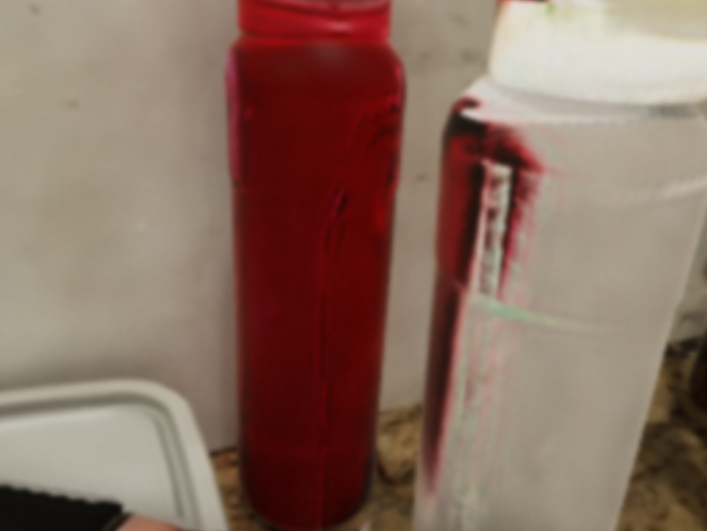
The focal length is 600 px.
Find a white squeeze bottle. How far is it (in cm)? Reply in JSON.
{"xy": [591, 215], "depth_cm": 12.0}
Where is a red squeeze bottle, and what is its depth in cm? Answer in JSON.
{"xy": [291, 101], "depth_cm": 16.9}
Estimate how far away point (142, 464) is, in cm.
20.4
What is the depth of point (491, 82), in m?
0.13
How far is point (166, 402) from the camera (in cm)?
22.5
